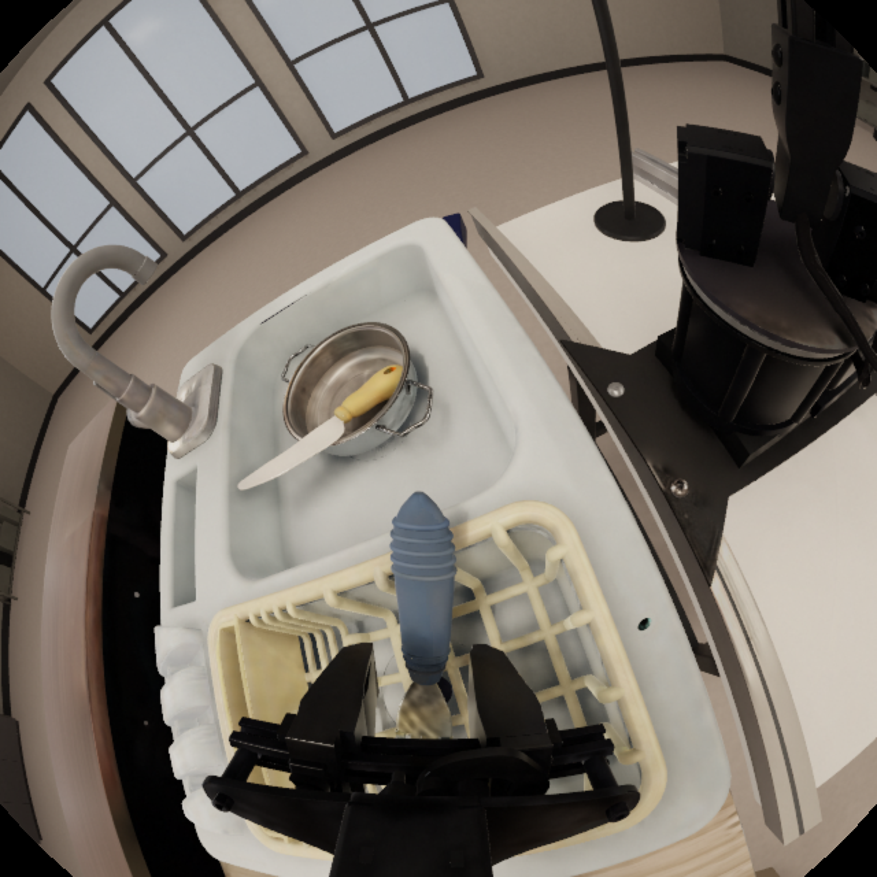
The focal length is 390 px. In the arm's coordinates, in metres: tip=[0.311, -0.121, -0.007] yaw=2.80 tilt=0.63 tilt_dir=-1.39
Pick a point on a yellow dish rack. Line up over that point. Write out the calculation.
Yellow dish rack: pixel (563, 532)
Where the gripper would land: (469, 662)
Gap right in the image ≈ 0.051 m
Gap up in the image ≈ 0.049 m
Image right, in the arm's axes = (cos(yaw), sin(yaw)) = (cos(2.80), sin(2.80)) = (-0.942, 0.335)
Image up, in the arm's axes = (-sin(yaw), cos(yaw)) = (-0.335, -0.942)
Move = gap right * image right + gap up * image up = 0.051 * (-0.942, 0.335) + 0.049 * (-0.335, -0.942) = (-0.064, -0.029) m
Target = tip + move = (0.311, -0.121) + (-0.064, -0.029) = (0.247, -0.150) m
Length of the move = sqrt((-0.064)^2 + (-0.029)^2) = 0.070 m
Lined up already (within 0.02 m)? 0.070 >= 0.02, so no
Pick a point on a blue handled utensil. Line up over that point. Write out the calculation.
Blue handled utensil: pixel (426, 566)
Where the gripper would land: (469, 662)
Gap right in the image ≈ 0.005 m, after correcting for the viewing angle (in raw pixels, the point is left of the landing spot)
Gap up in the image ≈ 0.038 m
Image right, in the arm's axes = (cos(yaw), sin(yaw)) = (cos(2.80), sin(2.80)) = (-0.942, 0.335)
Image up, in the arm's axes = (-sin(yaw), cos(yaw)) = (-0.335, -0.942)
Move = gap right * image right + gap up * image up = 0.005 * (-0.942, 0.335) + 0.038 * (-0.335, -0.942) = (-0.017, -0.034) m
Target = tip + move = (0.311, -0.121) + (-0.017, -0.034) = (0.294, -0.155) m
Length of the move = sqrt((-0.017)^2 + (-0.034)^2) = 0.038 m
Lined up already (within 0.02 m)? 0.038 >= 0.02, so no
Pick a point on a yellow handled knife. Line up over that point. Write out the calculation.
Yellow handled knife: pixel (381, 392)
Where the gripper would land: (469, 662)
Gap right in the image ≈ -0.050 m
Gap up in the image ≈ 0.159 m
Image right, in the arm's axes = (cos(yaw), sin(yaw)) = (cos(2.80), sin(2.80)) = (-0.942, 0.335)
Image up, in the arm's axes = (-sin(yaw), cos(yaw)) = (-0.335, -0.942)
Move = gap right * image right + gap up * image up = -0.050 * (-0.942, 0.335) + 0.159 * (-0.335, -0.942) = (-0.006, -0.167) m
Target = tip + move = (0.311, -0.121) + (-0.006, -0.167) = (0.305, -0.288) m
Length of the move = sqrt((-0.006)^2 + (-0.167)^2) = 0.167 m
Lined up already (within 0.02 m)? 0.167 >= 0.02, so no
